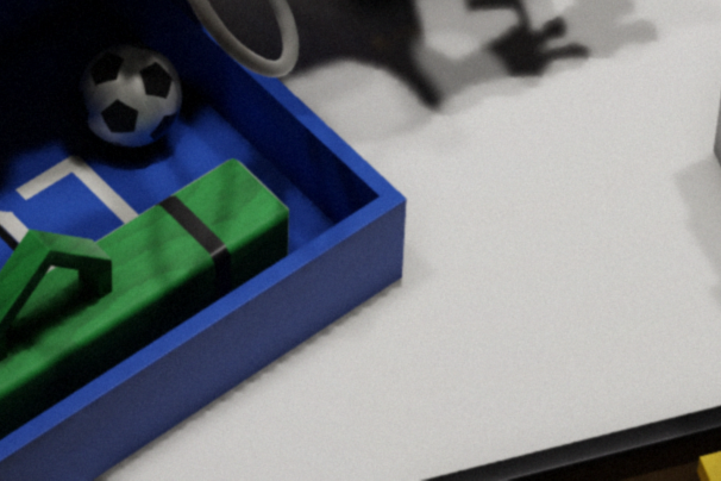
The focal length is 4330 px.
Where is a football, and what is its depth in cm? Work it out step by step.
Position in the image: (136, 106)
Edge pixels: (78, 94), (182, 94)
Apparent size = 182 - 78 = 104 px
Real size ≈ 2.2 cm
Distance = focal length × real size / apparent size = 4330 × 2.2 / 104 = 91.6 cm
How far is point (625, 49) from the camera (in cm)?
95.0
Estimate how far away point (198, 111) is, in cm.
92.6
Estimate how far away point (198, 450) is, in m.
0.87
